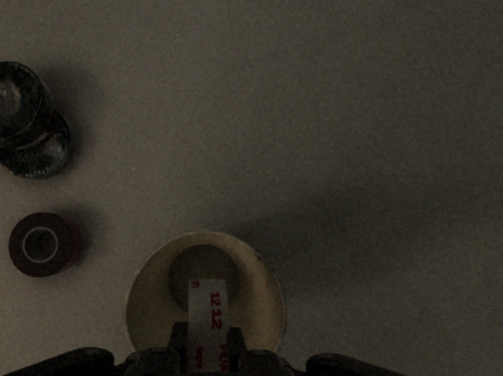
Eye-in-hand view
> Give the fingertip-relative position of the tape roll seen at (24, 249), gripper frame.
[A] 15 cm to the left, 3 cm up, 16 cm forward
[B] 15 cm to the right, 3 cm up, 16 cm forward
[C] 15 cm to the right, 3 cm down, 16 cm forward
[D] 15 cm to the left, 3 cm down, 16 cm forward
[A] 15 cm to the left, 3 cm up, 16 cm forward
